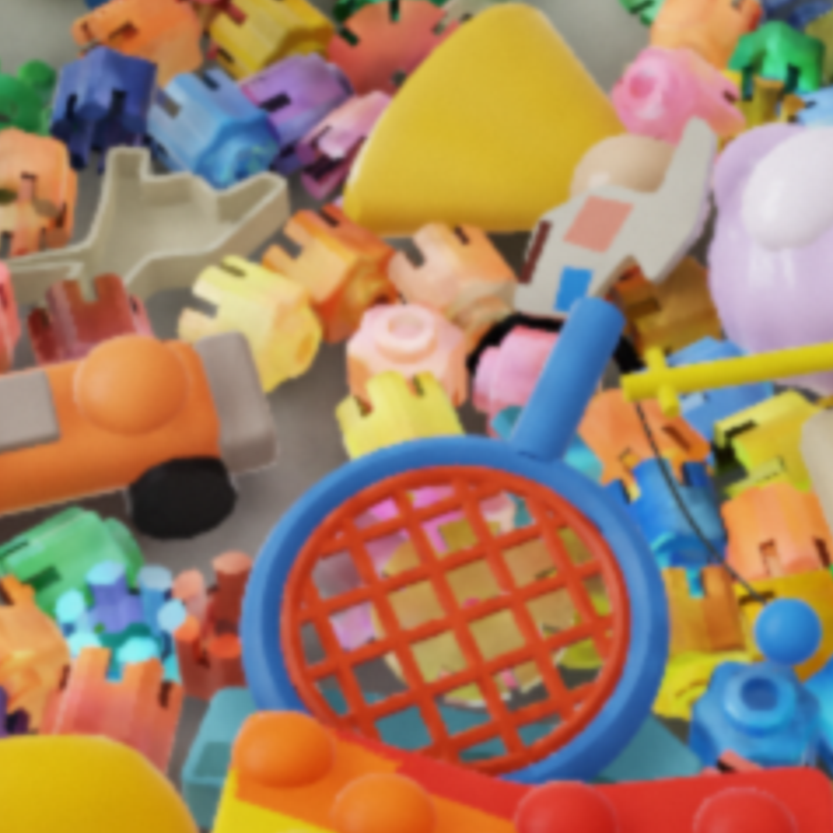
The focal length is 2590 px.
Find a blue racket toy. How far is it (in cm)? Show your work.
Location: (631, 677)
Opposite edges: (245, 592), (640, 531)
Size in pixels = sqrt((640 - 245)^2 + (592 - 531)^2) = 400 px
Physical size: about 5.8 cm
Depth = focal length * physical size / size in pixels = 2590 * 5.8 / 400 = 37.6 cm
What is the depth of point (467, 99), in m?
0.439
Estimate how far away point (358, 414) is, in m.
0.410
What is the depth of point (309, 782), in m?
0.344
